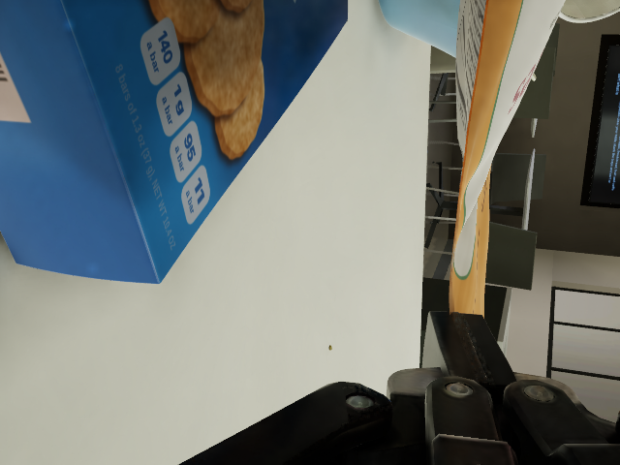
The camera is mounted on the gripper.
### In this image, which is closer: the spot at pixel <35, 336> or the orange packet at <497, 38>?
The nearer one is the orange packet at <497, 38>.

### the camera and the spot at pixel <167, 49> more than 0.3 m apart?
No.

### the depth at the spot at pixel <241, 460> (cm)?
Depth: 9.9 cm.

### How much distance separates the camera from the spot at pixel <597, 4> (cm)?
41.8 cm or so.

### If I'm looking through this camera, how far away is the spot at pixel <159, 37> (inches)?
About 5.2 in from the camera.

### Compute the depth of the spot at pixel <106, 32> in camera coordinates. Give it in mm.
118 mm.

